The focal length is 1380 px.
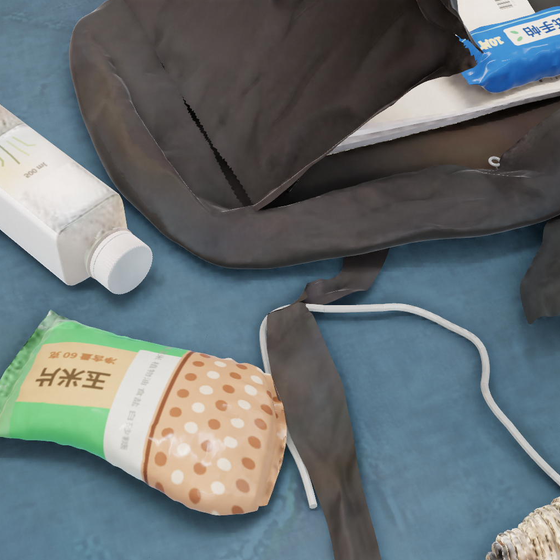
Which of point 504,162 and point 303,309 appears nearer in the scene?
point 303,309

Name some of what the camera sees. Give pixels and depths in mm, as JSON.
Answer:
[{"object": "white cord", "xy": [381, 306], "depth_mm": 857}]

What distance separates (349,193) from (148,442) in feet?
0.787

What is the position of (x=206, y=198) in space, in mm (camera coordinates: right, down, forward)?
(-49, -54, 912)

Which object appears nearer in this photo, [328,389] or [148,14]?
[328,389]

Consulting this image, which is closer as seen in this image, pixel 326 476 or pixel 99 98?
pixel 326 476

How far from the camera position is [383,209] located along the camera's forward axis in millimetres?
893

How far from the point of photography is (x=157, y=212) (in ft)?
2.956

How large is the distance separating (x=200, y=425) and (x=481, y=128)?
34.5 cm

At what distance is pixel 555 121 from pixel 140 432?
0.357m

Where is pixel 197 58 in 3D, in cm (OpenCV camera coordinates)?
(-5.8, -15.7, 97.7)

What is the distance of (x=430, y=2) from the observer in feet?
2.779

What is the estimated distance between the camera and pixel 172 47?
3.254ft

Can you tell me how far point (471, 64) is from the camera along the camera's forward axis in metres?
0.845

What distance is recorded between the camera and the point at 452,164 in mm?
929

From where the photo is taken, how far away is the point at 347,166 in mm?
952

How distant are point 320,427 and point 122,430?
0.119m

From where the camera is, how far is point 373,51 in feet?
2.906
